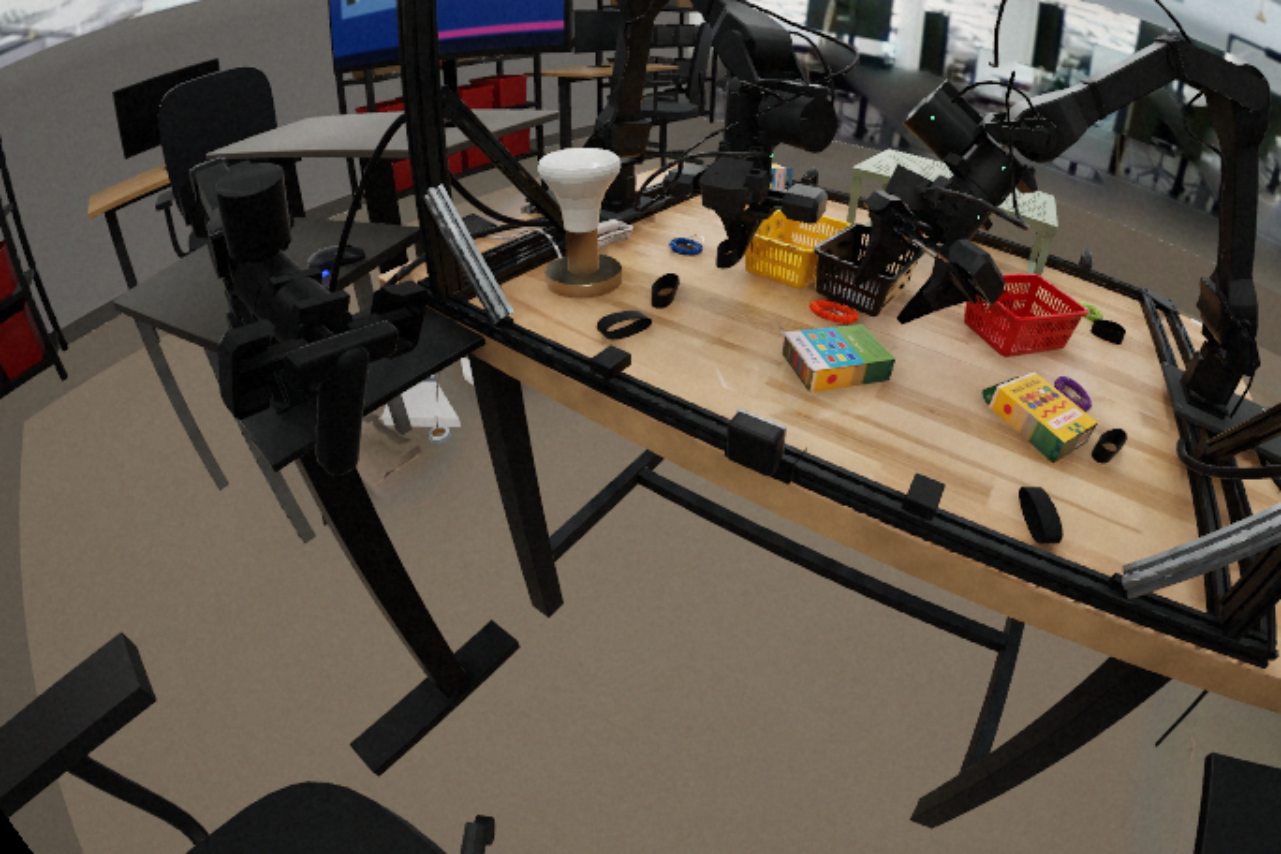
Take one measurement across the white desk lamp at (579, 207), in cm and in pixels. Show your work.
True size ≈ 18.1 cm
Endpoints: (578, 148), (581, 297)
Size in the image = √((581 − 578)² + (297 − 148)²) = 149 px
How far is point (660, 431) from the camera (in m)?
0.502
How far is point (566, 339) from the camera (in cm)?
60.3
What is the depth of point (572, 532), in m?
1.065
